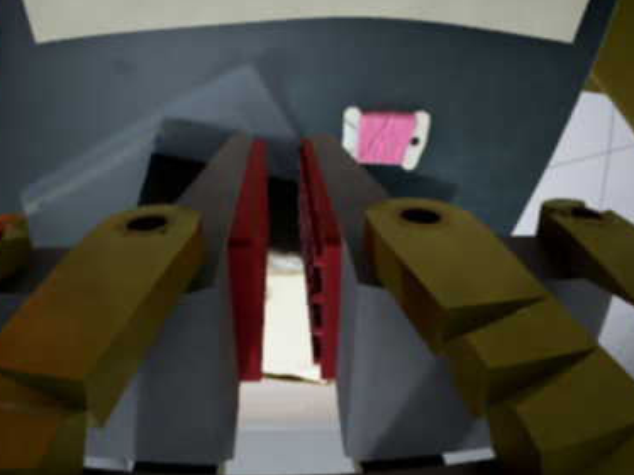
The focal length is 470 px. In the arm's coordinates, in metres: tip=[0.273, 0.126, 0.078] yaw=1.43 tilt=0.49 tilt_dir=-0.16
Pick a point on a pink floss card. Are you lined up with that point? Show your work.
Pink floss card: pixel (380, 133)
Where the gripper would land: (280, 2)
Error right in the picture ~ 0.047 m
Error up in the picture ~ -0.065 m
Picture right, in the arm's axes = (cos(yaw), sin(yaw)) = (cos(1.43), sin(1.43)) = (0.140, 0.990)
Picture up, in the arm's axes = (-sin(yaw), cos(yaw)) = (-0.990, 0.140)
Move = error right * picture right + error up * picture up = 0.047 * (0.140, 0.990) + (-0.065) * (-0.990, 0.140) = (0.071, 0.037) m
New position = tip + move = (0.273, 0.126) + (0.071, 0.037) = (0.344, 0.163) m
Length of the move = sqrt(0.071**2 + 0.037**2) = 0.080 m
Lined up (within 0.02 m)? 0.080 >= 0.02, so no
